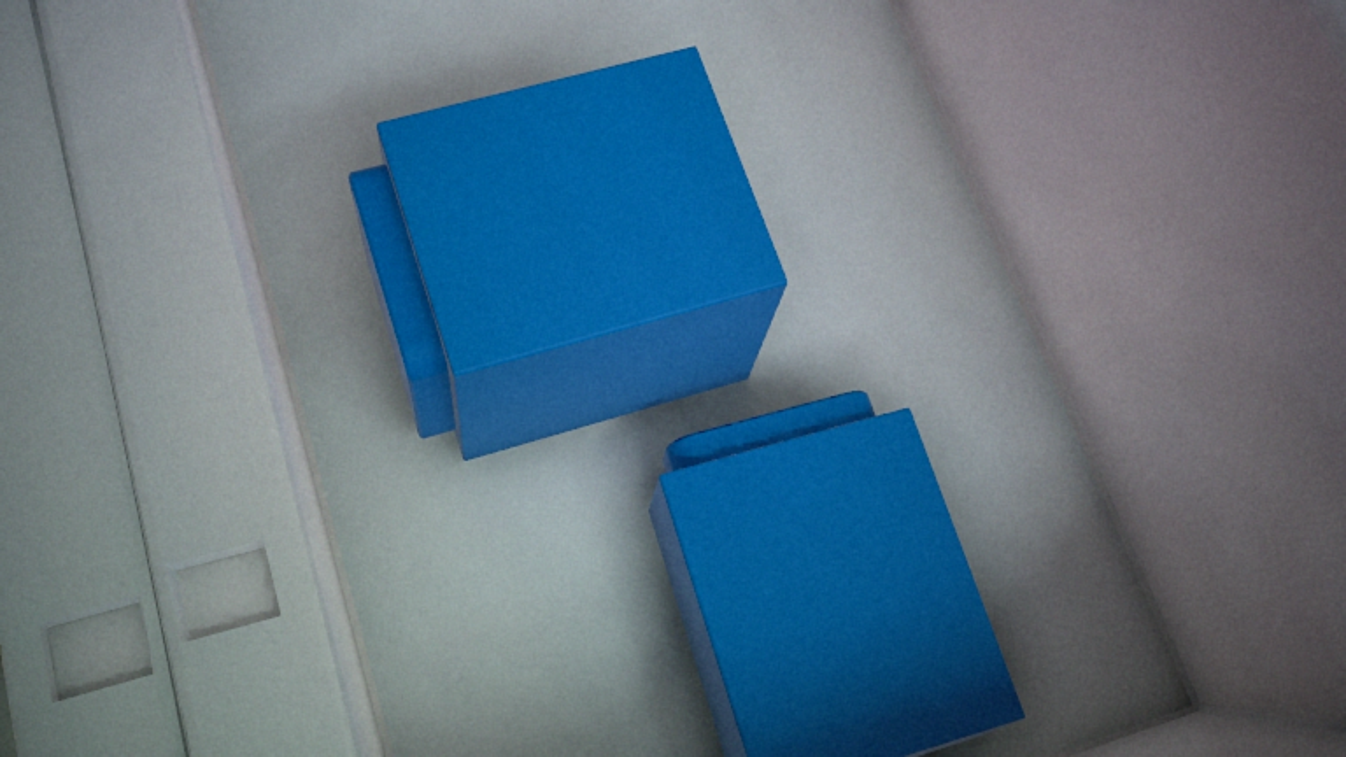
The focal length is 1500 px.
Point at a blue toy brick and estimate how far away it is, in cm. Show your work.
Location: (598, 193)
Endpoints: (380, 303), (753, 195)
Span in pixels = sqrt((753 - 380)**2 + (303 - 195)**2) = 388 px
True span ~ 4.4 cm
Depth = focal length * true span / span in pixels = 1500 * 4.4 / 388 = 17.0 cm
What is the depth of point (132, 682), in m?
0.103
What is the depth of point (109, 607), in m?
0.106
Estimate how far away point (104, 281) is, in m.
0.112
